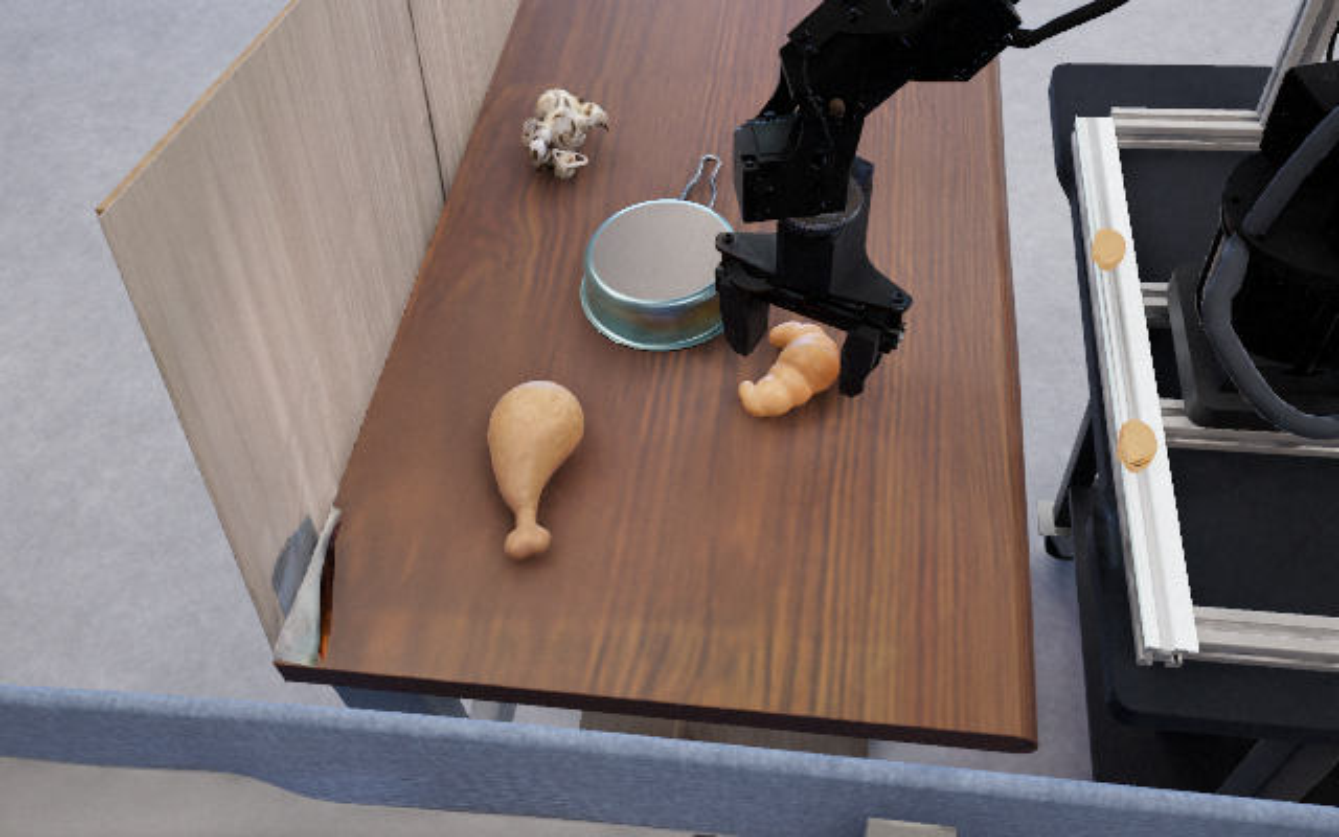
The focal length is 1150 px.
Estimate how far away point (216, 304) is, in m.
0.47
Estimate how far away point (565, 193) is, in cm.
72.7
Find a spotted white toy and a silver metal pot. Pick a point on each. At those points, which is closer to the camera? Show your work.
Spotted white toy: pixel (549, 139), depth: about 71.5 cm
Silver metal pot: pixel (666, 298), depth: about 62.2 cm
Depths: 62.2 < 71.5
Answer: silver metal pot
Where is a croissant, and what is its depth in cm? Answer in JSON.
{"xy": [781, 386], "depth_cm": 59.2}
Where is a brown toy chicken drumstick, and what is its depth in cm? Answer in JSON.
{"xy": [536, 423], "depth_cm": 56.9}
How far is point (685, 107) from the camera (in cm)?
77.1
